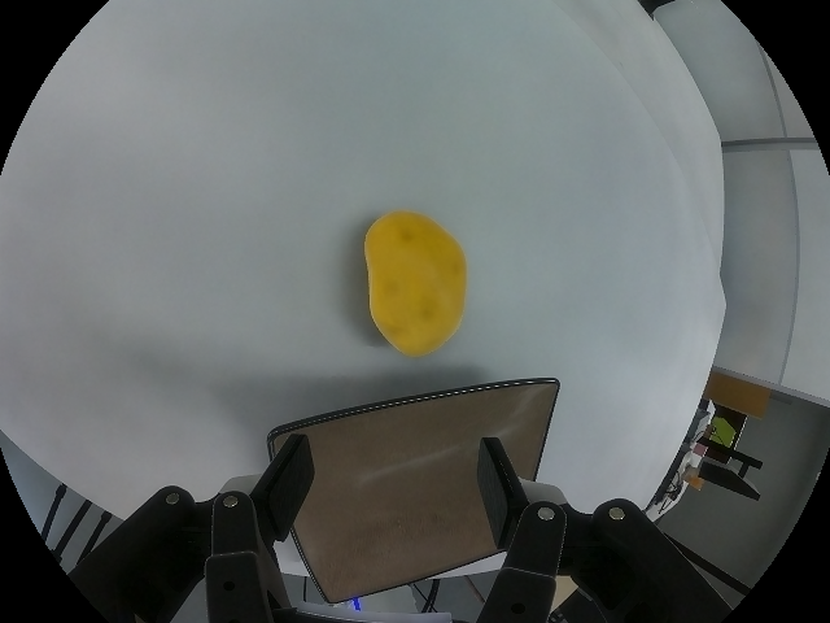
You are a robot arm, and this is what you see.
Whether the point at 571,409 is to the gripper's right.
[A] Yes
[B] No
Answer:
[A]
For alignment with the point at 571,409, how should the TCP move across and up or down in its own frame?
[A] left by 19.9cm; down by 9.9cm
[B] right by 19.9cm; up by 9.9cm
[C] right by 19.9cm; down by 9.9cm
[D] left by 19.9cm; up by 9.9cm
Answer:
[C]
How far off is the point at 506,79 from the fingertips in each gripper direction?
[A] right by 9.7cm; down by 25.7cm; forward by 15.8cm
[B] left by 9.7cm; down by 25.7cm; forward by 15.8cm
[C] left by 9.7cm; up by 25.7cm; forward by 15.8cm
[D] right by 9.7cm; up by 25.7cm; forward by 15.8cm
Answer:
[D]
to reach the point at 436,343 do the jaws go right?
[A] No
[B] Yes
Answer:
[B]
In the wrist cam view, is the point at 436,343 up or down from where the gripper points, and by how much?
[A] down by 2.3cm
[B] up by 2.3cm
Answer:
[B]
